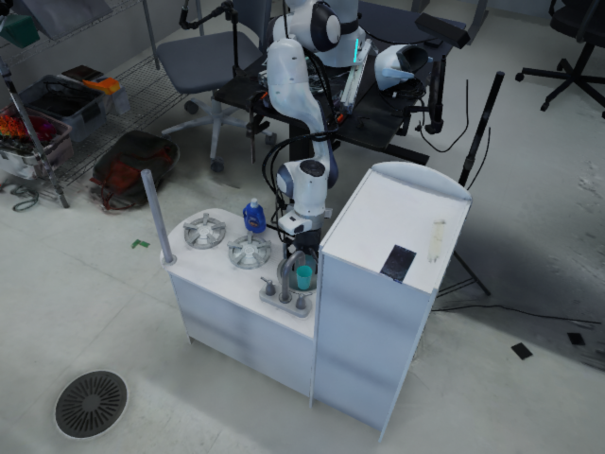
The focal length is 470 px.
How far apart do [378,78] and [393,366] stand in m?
0.853

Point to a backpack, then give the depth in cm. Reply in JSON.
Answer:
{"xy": [132, 160], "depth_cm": 227.5}

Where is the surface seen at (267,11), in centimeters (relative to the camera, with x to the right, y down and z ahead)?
(-15.5, -94.3, 205.8)

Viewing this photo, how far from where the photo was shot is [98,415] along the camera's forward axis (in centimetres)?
155.7

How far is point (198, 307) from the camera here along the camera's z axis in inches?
59.34

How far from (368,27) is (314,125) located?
0.856 meters

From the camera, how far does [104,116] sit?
2418mm

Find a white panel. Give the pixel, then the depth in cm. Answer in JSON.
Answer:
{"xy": [401, 169], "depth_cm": 113.2}

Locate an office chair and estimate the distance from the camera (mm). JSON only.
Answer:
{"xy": [211, 71], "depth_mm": 2192}

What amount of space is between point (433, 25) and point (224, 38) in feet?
5.069

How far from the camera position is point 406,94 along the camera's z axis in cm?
153.2

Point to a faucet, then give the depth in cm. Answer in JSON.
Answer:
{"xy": [289, 261], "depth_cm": 124.6}

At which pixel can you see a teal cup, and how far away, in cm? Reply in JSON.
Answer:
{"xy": [305, 284], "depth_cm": 143.3}

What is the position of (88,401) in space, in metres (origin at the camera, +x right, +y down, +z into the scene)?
(-0.724, 0.590, 1.588)

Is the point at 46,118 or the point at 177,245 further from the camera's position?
the point at 46,118

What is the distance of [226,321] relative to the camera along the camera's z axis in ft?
4.828

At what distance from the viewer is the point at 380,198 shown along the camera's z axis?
110.2cm

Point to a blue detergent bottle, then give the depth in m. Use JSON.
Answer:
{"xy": [250, 220], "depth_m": 1.495}

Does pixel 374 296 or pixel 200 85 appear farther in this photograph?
pixel 200 85

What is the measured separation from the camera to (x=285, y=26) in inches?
47.09

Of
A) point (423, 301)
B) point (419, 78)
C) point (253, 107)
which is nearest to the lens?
point (423, 301)

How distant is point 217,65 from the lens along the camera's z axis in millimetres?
2229

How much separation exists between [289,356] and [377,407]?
297 millimetres
